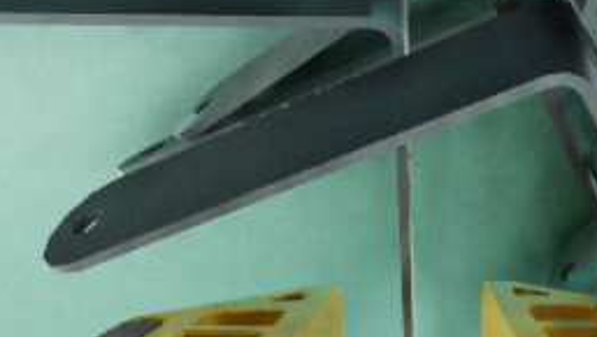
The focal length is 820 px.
Going straight from point 554,224 to the dark grey bracket @ 403,103 covers 8cm.
In camera coordinates, point 128,101 has a depth of 16cm.
The camera sees point 400,33 at a depth of 10cm.
Relative to the camera, point 554,224 sits at a depth of 17cm.
Looking through the camera, the dark grey bracket @ 403,103 is about 10cm away.
The distance between the camera and point 256,177 comes out to 11cm.
